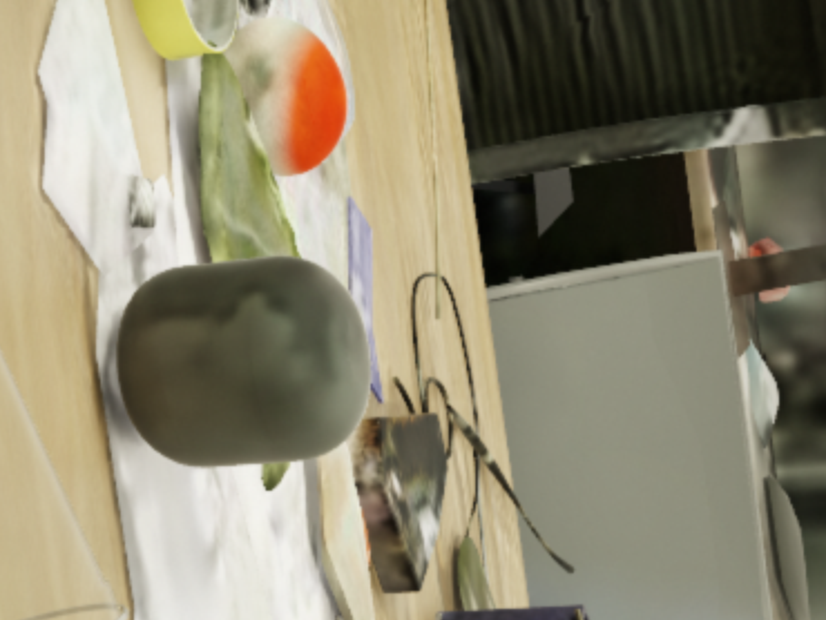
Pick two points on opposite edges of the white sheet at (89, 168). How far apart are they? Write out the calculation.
Actual size: about 12.6 cm
Opposite edges: (55, 3), (111, 271)
Size in pixels = sqrt((111 - 55)^2 + (271 - 3)^2) = 274 px
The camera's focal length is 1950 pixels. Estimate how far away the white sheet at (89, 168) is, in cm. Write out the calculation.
Depth = focal length * actual size / size in pixels = 1950 * 12.6 / 274 = 89.7 cm
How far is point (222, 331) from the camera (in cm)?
85.8
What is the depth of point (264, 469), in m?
1.065
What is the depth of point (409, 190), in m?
1.434
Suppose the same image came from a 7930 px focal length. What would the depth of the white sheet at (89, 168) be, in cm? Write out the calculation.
Depth = focal length * actual size / size in pixels = 7930 * 12.6 / 274 = 364.7 cm
